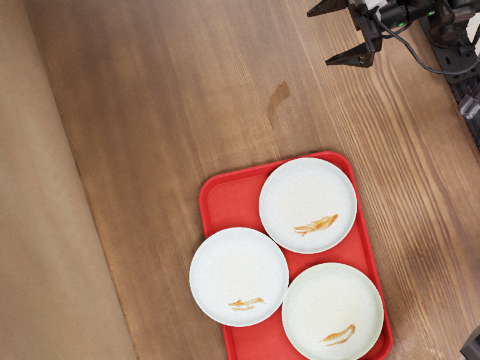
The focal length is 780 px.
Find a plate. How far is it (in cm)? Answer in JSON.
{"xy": [340, 324], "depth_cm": 143.1}
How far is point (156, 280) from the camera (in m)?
1.495
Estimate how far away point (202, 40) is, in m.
1.596
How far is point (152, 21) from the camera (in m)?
1.619
